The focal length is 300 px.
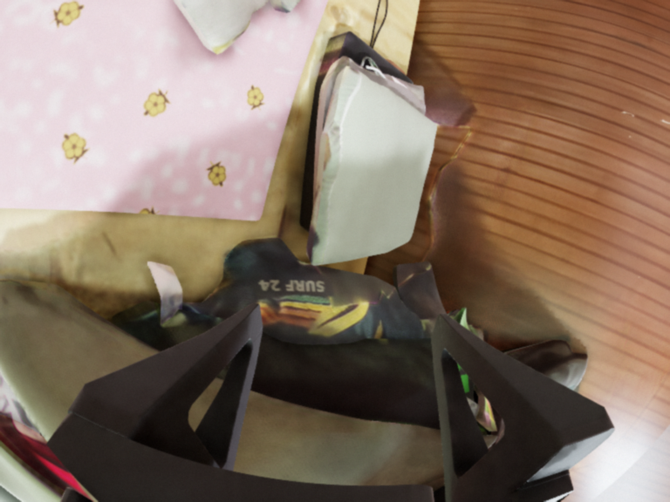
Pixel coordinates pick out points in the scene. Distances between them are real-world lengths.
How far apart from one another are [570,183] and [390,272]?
35.3 cm

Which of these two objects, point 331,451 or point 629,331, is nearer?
point 331,451

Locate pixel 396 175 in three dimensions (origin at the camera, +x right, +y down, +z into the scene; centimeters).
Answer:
(7.6, -9.3, 35.6)

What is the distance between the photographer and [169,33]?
170mm

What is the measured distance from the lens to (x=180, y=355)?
2.54 inches

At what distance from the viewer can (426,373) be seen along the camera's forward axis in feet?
0.904

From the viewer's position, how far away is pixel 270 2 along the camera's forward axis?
0.217 metres

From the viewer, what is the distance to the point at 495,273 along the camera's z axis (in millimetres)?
428

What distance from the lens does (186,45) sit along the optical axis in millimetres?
186

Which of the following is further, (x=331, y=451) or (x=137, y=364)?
(x=331, y=451)

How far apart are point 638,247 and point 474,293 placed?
287 millimetres

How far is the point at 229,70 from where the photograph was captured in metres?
0.225

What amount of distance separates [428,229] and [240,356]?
443mm

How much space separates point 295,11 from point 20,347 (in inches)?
15.10

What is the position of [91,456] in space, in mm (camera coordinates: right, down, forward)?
(-43, 36, 31)

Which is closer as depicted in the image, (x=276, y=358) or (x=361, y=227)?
(x=276, y=358)

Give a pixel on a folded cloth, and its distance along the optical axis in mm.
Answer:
(353, 223), 319 mm

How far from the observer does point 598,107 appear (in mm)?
275
